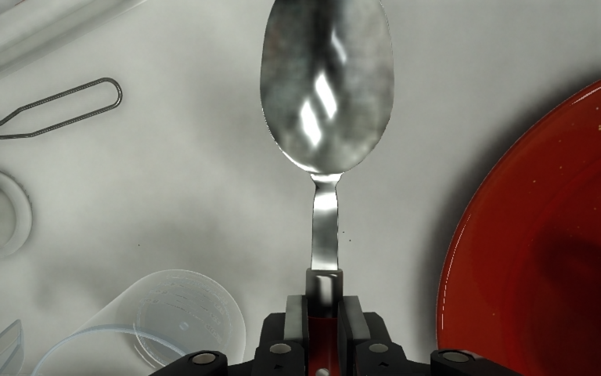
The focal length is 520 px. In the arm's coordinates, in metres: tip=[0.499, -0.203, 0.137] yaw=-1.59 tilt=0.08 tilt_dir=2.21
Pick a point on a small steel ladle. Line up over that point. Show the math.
Small steel ladle: pixel (43, 101)
Going straight down, the gripper lands at: (327, 234)
Offset right in the picture ≈ -0.146 m
Offset up in the picture ≈ 0.069 m
Picture right, in the arm's axes = (cos(yaw), sin(yaw)) = (cos(-1.59), sin(-1.59)) = (-0.019, -1.000)
Picture up, in the arm's axes = (-sin(yaw), cos(yaw)) = (1.000, -0.019)
Move = offset right * picture right + offset up * picture up = -0.146 * (-0.019, -1.000) + 0.069 * (1.000, -0.019) = (0.072, 0.145) m
Goal = tip + move = (0.499, -0.203) + (0.072, 0.145) = (0.571, -0.058) m
Length of the move = sqrt(0.072^2 + 0.145^2) = 0.162 m
Already lined up (within 0.02 m)? 0.162 >= 0.02, so no
